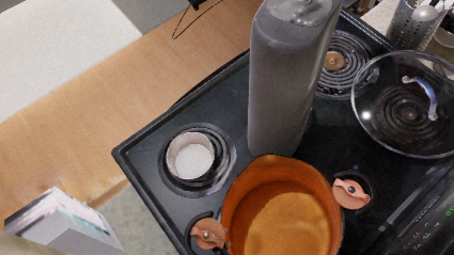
Measure the width of the small round bowl located at column 185, row 158 from the image.
A) 15.2 cm B) 10.7 cm
-> B
From where this photo was taken, how far away is the tall dark grey container located at column 282, row 37?
A) 53.4 cm B) 264.7 cm C) 91.1 cm D) 155.3 cm
-> A
